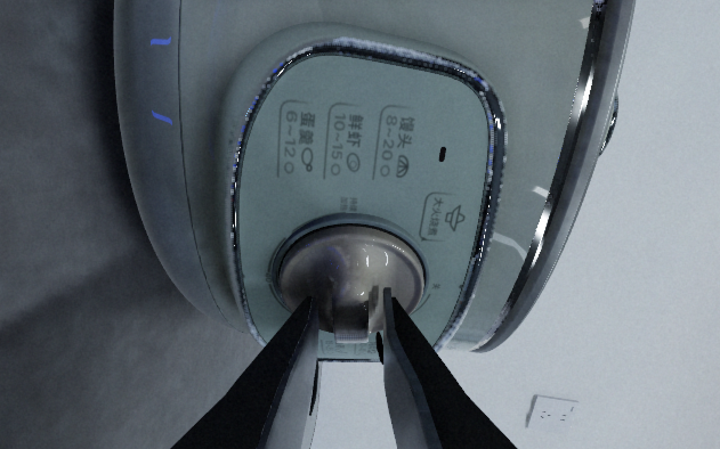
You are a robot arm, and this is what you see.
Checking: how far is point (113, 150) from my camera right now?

136 mm

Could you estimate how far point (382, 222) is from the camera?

101 mm

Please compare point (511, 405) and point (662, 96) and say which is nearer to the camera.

point (662, 96)

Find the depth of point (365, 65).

90 mm

